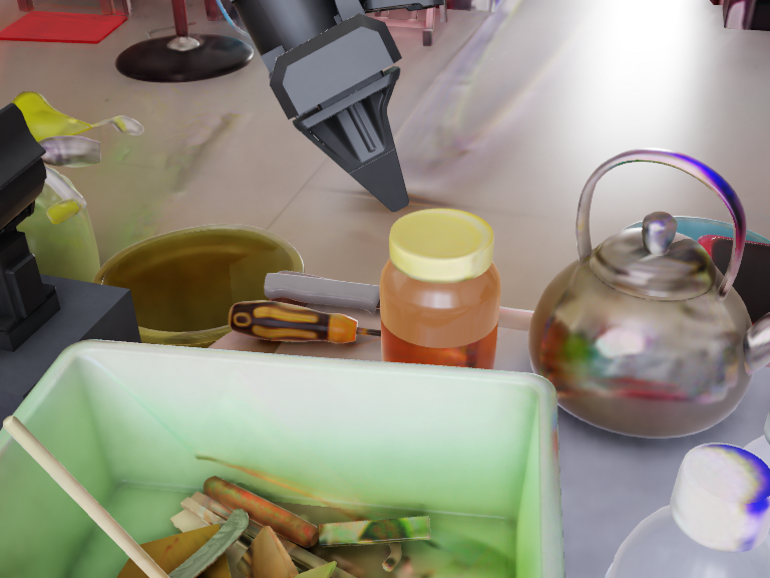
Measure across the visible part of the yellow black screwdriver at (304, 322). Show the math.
Physical size ≈ 2.8 cm
Endpoints: (302, 340), (307, 308)
Size in the image = √((307 - 302)² + (340 - 308)²) = 32 px
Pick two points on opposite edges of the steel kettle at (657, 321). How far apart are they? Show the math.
Physical size ≈ 19.4 cm
Endpoints: (613, 432), (717, 172)
Size in the image = √((717 - 613)² + (432 - 172)²) = 280 px
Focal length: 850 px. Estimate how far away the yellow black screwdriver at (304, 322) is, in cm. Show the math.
Distance = focal length · physical size / size in the image = 850 · 2.8 / 32 = 74.4 cm
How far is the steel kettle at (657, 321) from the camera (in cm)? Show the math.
Distance = focal length · physical size / size in the image = 850 · 19.4 / 280 = 58.9 cm
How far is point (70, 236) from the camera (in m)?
1.503
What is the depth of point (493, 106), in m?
2.428
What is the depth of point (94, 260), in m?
1.597
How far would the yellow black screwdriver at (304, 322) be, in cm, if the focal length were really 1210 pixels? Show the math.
Distance = focal length · physical size / size in the image = 1210 · 2.8 / 32 = 105.9 cm
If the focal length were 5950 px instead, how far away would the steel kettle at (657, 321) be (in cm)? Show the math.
Distance = focal length · physical size / size in the image = 5950 · 19.4 / 280 = 412.2 cm
